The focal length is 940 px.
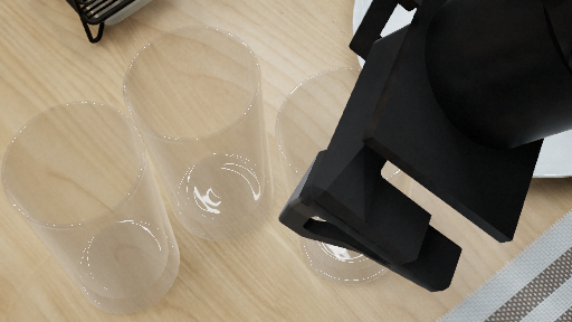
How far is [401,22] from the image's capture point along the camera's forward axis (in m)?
0.553

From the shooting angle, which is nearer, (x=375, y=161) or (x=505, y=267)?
(x=375, y=161)

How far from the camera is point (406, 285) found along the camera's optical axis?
0.479 m

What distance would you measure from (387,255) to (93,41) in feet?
0.978

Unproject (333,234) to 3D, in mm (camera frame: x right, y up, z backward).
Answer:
(19, -29, -376)

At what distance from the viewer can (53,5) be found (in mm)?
587

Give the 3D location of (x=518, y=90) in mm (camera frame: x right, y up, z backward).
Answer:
(72, 22, -290)

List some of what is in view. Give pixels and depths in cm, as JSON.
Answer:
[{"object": "clear glass", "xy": [92, 187], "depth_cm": 46.9}]

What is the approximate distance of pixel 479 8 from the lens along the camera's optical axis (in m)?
0.299

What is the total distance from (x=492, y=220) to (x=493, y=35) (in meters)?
0.065

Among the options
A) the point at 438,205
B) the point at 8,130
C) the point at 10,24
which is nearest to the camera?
the point at 438,205

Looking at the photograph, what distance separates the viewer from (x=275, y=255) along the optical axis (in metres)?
0.492

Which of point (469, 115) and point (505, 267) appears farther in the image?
point (505, 267)

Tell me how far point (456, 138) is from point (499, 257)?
0.182 meters

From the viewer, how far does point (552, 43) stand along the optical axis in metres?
0.273

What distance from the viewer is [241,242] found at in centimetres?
49.7

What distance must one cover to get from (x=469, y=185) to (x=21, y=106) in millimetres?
321

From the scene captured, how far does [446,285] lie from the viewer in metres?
0.340
